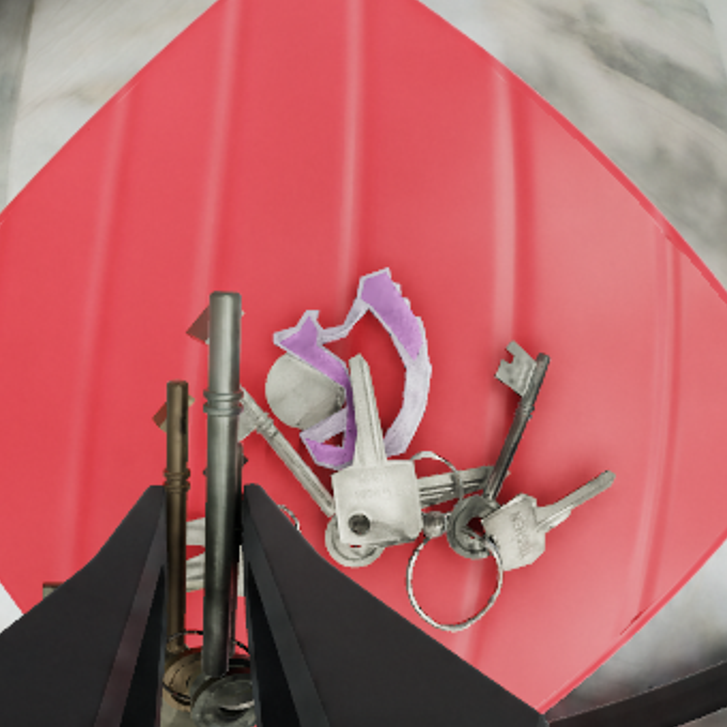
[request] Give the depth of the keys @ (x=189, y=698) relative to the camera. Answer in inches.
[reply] ~4.5 inches
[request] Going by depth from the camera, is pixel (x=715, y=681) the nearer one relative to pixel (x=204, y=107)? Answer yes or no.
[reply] No
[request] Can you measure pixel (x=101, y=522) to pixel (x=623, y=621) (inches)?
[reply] ~7.3 inches
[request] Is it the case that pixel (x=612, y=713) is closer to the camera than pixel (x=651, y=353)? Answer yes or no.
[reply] No
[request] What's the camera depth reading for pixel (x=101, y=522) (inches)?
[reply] ~7.8 inches
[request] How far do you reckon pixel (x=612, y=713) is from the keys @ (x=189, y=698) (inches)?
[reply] ~22.6 inches
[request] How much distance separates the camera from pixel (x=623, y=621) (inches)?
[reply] ~7.5 inches
